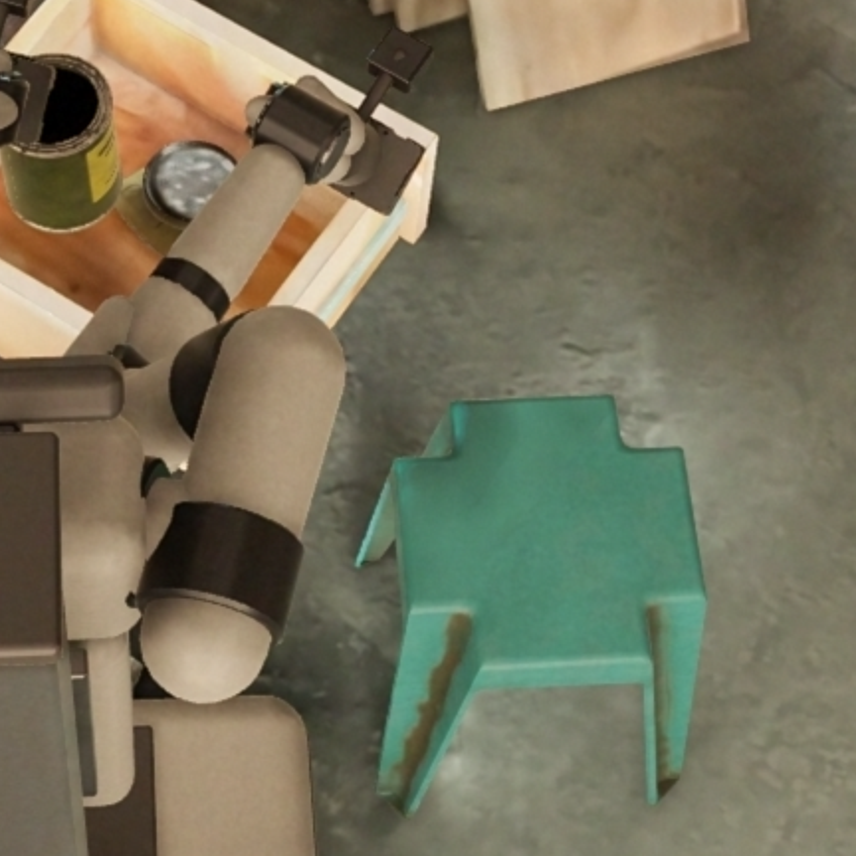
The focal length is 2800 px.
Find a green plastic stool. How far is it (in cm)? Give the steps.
Position in the image: (518, 579)
Edges: (402, 611), (706, 596)
Size in the image = √((706 − 402)² + (611 − 596)²) = 304 px
Physical size ≈ 26.4 cm
Depth = focal length × physical size ÷ size in the image = 2800 × 26.4 ÷ 304 = 243.2 cm
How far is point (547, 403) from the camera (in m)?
2.523
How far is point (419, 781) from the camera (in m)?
2.583
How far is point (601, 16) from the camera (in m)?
3.065
